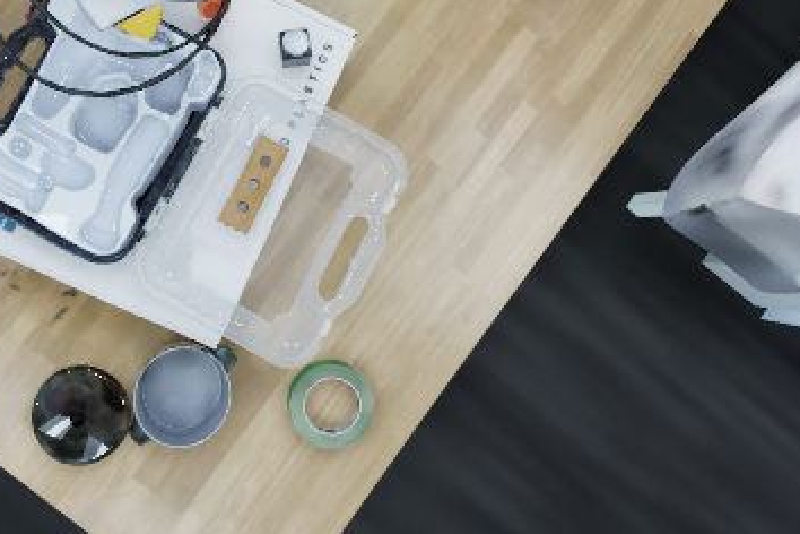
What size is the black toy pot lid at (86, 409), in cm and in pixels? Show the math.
True size ≈ 12.1 cm
Opposite edges: (45, 451), (116, 380)
Size in pixels = √((116 - 45)² + (451 - 380)²) = 100 px
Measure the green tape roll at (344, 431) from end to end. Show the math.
True size ≈ 11.3 cm
Opposite edges: (329, 359), (329, 448)
Size in pixels = 448 - 359 = 89 px
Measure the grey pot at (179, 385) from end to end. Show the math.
True size ≈ 13.3 cm
Opposite edges: (174, 447), (189, 341)
Size in pixels = √((189 - 174)² + (447 - 341)²) = 107 px
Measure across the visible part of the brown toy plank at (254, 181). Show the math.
True size ≈ 11.5 cm
Opposite edges: (231, 228), (275, 142)
Size in pixels = √((275 - 231)² + (228 - 142)²) = 97 px
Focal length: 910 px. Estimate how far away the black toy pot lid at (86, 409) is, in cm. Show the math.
Distance from the camera = focal length · true size / size in pixels = 910 · 12.1 / 100 = 110.1 cm
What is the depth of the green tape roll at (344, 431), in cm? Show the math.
Distance from the camera = focal length · true size / size in pixels = 910 · 11.3 / 89 = 115.5 cm
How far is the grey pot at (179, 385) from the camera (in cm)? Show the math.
Distance from the camera = focal length · true size / size in pixels = 910 · 13.3 / 107 = 113.1 cm
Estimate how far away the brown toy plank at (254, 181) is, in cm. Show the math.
Distance from the camera = focal length · true size / size in pixels = 910 · 11.5 / 97 = 107.9 cm
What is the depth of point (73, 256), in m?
1.060
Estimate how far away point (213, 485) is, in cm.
117.1
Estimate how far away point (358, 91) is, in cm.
123.0
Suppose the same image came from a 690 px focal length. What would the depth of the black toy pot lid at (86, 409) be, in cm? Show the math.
Distance from the camera = focal length · true size / size in pixels = 690 · 12.1 / 100 = 83.5 cm
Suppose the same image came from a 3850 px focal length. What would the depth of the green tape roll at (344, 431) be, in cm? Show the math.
Distance from the camera = focal length · true size / size in pixels = 3850 · 11.3 / 89 = 488.8 cm
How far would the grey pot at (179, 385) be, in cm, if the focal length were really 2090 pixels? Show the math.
Distance from the camera = focal length · true size / size in pixels = 2090 · 13.3 / 107 = 259.8 cm
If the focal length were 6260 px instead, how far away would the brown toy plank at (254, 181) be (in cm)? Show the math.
Distance from the camera = focal length · true size / size in pixels = 6260 · 11.5 / 97 = 742.2 cm
